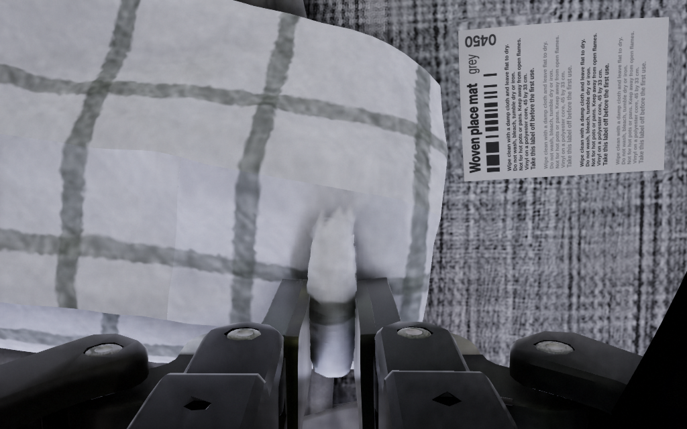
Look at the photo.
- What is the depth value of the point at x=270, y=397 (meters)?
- It's about 0.077 m away.
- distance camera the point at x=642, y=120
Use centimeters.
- Roughly 19.1 cm from the viewpoint.
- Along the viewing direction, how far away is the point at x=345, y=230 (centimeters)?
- Around 12.8 cm.
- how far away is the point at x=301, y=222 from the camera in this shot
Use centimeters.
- 13.3 cm.
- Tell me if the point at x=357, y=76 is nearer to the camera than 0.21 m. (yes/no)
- Yes
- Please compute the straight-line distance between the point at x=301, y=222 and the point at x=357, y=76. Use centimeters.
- Straight line: 4.1 cm.
